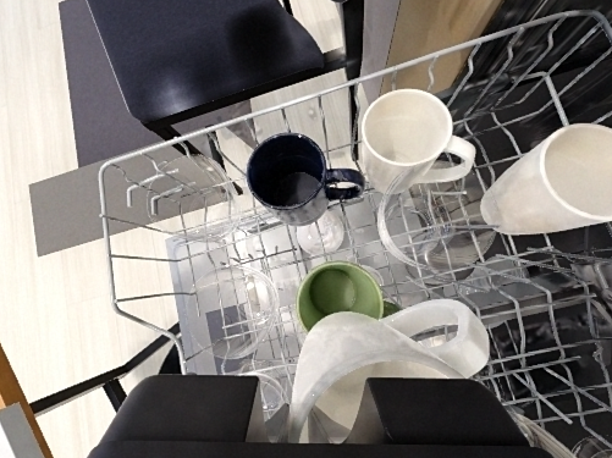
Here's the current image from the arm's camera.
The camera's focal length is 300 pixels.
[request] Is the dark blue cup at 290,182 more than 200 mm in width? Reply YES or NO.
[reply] NO
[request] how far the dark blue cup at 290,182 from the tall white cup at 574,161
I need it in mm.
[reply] Roughly 302 mm.
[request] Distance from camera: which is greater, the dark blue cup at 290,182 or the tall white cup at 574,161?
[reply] Probably the dark blue cup.
